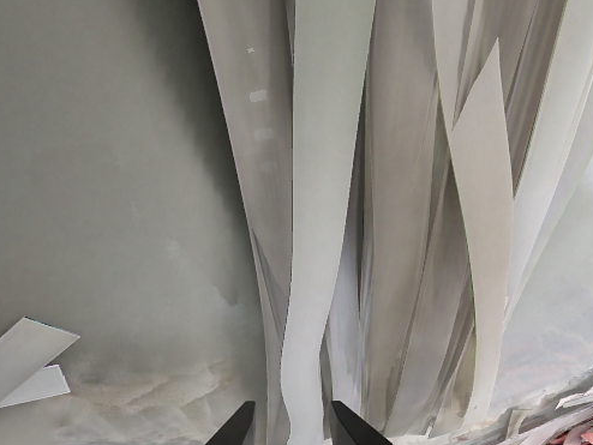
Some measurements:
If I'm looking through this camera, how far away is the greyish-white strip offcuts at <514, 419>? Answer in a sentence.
The greyish-white strip offcuts at <514, 419> is at a depth of 0.288 metres.
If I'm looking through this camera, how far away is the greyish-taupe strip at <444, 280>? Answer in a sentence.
The greyish-taupe strip at <444, 280> is at a depth of 0.137 metres.
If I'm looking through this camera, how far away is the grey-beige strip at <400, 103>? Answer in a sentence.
The grey-beige strip at <400, 103> is at a depth of 0.096 metres.
